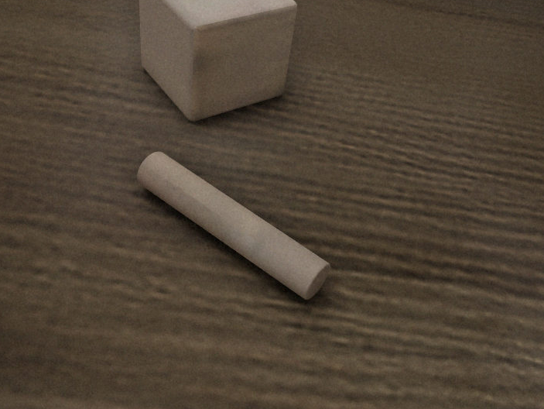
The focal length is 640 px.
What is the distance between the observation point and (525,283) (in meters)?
0.143

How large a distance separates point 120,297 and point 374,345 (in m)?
0.052

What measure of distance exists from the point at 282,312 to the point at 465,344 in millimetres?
38

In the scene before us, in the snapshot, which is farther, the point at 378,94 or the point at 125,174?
the point at 378,94

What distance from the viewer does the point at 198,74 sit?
15.7cm

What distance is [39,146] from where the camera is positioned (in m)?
0.155

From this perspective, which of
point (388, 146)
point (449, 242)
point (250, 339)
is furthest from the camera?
point (388, 146)

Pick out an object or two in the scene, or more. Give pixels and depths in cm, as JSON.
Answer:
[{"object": "wooden dowel", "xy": [176, 189], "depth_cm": 13.9}, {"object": "light wooden block", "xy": [188, 17], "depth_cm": 14.9}]

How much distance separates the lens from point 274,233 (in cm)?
13.2

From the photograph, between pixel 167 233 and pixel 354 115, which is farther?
pixel 354 115

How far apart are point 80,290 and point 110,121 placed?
0.174 feet

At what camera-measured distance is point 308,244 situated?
0.471 feet

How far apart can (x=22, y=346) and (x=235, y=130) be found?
0.076m

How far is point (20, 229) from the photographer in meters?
0.137

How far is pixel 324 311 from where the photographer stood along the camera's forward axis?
131mm

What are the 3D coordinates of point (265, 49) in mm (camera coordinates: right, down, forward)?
(-2, -40, 164)

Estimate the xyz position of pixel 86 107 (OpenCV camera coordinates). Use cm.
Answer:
(-4.8, -2.5, 16.7)

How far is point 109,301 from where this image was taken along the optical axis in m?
0.127
